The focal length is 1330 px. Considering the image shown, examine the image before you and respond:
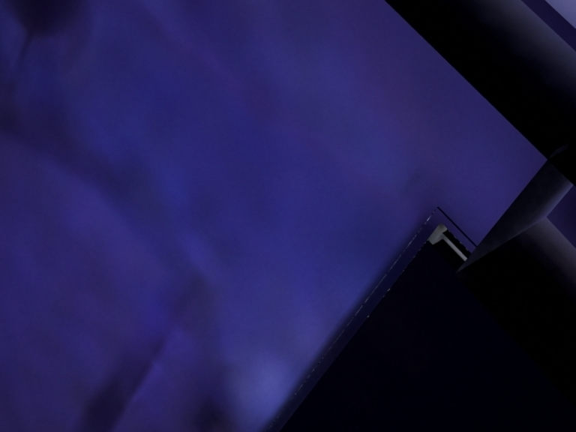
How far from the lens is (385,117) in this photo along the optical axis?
2.494 metres

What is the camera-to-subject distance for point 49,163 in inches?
125.23

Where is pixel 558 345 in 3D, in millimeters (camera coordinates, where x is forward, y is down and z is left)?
(2129, 207, -432)

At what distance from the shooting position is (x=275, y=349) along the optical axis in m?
2.880

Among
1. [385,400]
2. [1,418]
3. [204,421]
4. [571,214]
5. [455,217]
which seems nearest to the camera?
[571,214]

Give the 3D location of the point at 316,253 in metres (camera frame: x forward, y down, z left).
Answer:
(2.716, 0.077, -0.057)

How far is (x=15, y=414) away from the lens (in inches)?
142.28

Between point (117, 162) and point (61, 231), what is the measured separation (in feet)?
1.022

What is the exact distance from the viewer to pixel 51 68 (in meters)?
3.070

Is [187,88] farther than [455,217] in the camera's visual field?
Yes

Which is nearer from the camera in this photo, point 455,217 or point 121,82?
point 455,217

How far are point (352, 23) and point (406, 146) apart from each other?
0.250 metres

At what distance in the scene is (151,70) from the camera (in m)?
2.859

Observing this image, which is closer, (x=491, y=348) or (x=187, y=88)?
(x=491, y=348)

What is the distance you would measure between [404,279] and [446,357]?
6.56 inches

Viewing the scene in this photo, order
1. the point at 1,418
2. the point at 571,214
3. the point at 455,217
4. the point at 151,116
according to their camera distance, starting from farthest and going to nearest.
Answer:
the point at 1,418 → the point at 151,116 → the point at 455,217 → the point at 571,214

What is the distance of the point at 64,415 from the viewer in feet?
11.378

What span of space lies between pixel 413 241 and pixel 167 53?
0.685 metres

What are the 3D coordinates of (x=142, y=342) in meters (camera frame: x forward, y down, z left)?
(3.167, 0.301, 0.347)

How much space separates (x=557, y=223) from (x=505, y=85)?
15.15 inches

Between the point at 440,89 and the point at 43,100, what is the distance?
3.666 feet

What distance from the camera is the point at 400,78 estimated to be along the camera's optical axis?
8.020 ft

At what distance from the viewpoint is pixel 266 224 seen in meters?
2.780
